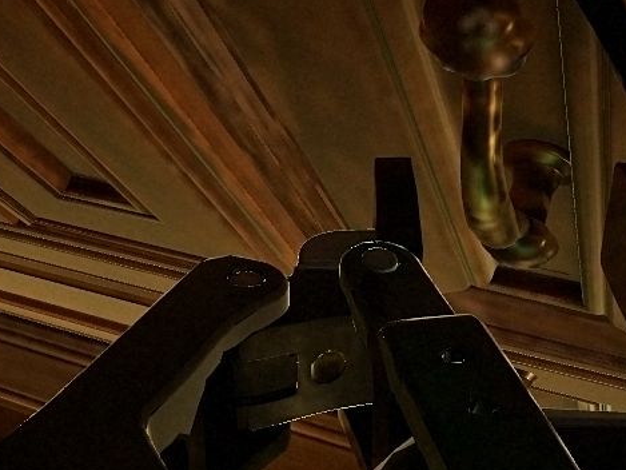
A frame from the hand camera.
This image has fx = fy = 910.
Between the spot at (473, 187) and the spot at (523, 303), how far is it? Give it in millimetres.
143 mm
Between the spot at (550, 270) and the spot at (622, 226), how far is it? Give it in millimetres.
124 mm
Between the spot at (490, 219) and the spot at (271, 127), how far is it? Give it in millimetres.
85 mm
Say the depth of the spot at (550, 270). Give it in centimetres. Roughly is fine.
28 cm
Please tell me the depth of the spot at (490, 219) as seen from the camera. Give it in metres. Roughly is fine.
0.16 m
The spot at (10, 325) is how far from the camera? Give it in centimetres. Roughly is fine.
76 cm
